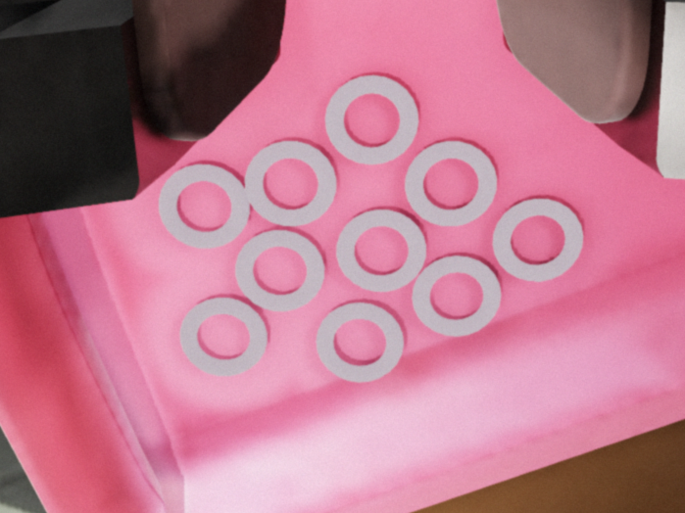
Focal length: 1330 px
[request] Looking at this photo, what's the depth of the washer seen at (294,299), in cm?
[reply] Roughly 19.7 cm.
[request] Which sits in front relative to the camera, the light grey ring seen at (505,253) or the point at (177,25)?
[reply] That's the point at (177,25).
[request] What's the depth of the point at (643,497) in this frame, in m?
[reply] Approximately 0.216 m.
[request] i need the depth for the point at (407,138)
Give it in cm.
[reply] Close to 18.6 cm.
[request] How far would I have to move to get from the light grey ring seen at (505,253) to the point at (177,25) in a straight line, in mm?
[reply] Around 94 mm.
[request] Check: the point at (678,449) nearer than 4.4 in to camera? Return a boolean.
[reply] False
